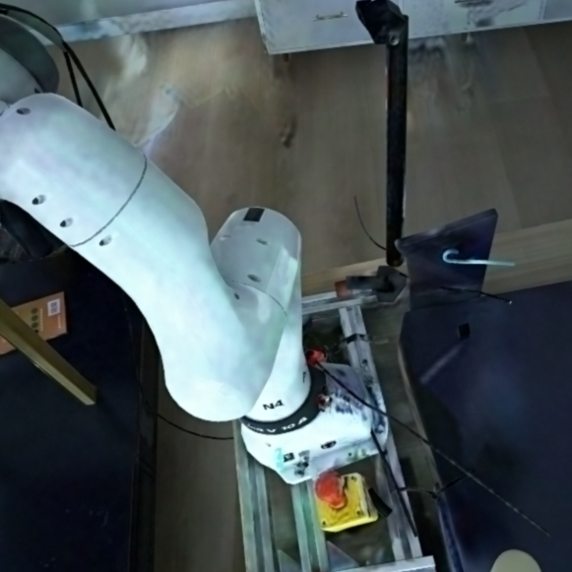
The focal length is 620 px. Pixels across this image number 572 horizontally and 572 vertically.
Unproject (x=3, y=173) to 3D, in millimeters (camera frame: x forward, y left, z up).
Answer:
(500, 231, 92)

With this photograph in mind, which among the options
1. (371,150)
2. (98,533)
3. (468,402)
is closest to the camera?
(468,402)

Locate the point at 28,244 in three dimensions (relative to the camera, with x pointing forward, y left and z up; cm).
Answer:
(148.8, 62.7, 10.0)

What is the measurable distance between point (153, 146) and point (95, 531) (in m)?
1.668

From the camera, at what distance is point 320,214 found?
216.0 centimetres

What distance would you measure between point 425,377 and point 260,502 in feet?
1.027

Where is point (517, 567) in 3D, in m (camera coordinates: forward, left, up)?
(0.388, -0.144, -0.176)

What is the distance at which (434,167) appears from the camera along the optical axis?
2200 mm

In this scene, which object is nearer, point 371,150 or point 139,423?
point 139,423

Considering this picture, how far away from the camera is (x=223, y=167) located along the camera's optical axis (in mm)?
2371

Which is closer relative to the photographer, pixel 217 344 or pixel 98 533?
pixel 217 344

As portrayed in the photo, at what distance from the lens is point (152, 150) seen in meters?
2.498

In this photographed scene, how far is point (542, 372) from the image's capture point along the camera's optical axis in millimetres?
935

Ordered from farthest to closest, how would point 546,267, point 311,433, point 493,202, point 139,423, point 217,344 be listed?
point 493,202 → point 139,423 → point 546,267 → point 311,433 → point 217,344

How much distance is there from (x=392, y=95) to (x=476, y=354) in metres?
0.423

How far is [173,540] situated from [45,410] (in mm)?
493

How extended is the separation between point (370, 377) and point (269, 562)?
0.308 metres

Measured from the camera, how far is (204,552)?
1.569 m

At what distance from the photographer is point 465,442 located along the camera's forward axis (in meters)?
0.889

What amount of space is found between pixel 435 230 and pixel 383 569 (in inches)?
19.13

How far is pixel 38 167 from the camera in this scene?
1.618ft

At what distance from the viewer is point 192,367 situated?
593mm

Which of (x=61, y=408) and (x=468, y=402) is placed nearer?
(x=468, y=402)
